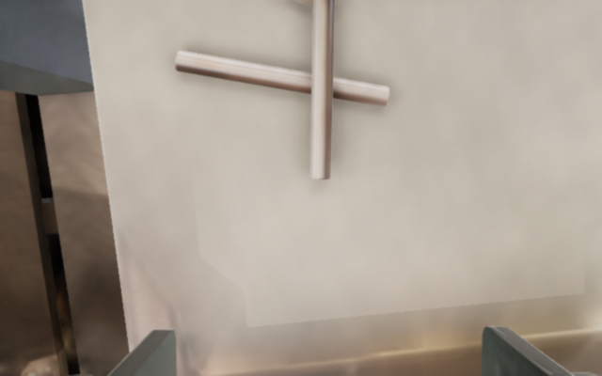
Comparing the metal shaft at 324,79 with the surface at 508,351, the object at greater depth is the metal shaft at 324,79.
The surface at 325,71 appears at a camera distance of 257 millimetres.
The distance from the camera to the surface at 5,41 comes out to 506 millimetres.
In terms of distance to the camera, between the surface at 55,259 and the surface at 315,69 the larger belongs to the surface at 55,259.
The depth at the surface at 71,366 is 1030 millimetres.
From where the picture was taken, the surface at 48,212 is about 882 millimetres away.
